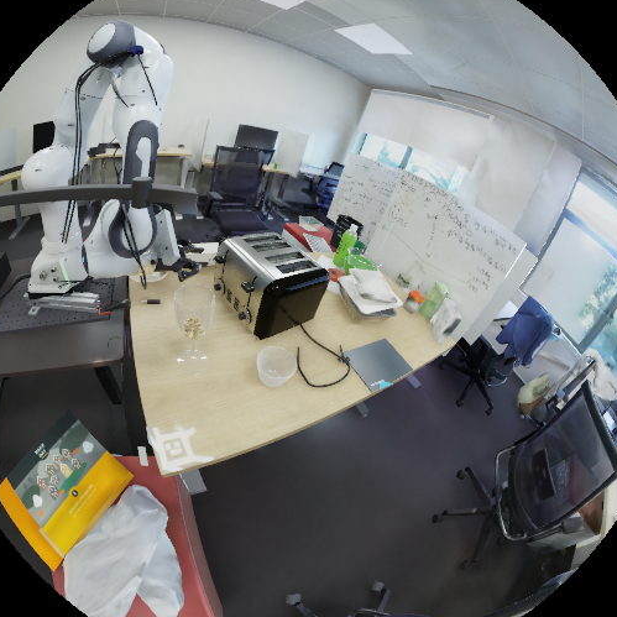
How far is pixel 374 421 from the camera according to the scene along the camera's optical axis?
146.9 centimetres

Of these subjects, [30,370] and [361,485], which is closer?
[30,370]

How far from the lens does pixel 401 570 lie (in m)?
0.74

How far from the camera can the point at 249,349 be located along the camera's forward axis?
0.67m

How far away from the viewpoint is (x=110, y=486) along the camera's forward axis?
365 millimetres

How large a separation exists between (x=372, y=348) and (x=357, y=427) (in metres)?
0.82

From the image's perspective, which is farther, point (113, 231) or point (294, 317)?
point (294, 317)

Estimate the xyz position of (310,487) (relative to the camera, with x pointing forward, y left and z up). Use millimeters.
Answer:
(1047, -14, -869)

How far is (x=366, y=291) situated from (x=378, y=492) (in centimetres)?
108.3

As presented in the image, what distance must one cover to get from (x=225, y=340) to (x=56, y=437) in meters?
0.56

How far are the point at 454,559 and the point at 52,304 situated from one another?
2131 mm

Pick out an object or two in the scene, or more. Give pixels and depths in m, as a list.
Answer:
- baking kit box (63, 474): 0.319 m
- white crumpled sheet (139, 549): 0.224 m
- wine glass (198, 301): 0.508 m
- dark flat rectangular slab (378, 360): 0.781 m

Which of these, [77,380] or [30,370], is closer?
[30,370]

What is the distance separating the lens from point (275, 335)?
0.73 metres

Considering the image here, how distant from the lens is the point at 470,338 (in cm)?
128.6

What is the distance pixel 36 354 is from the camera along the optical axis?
395mm

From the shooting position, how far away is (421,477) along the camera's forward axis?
1.21 metres

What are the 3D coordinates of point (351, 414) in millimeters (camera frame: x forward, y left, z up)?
(1464, -264, -644)
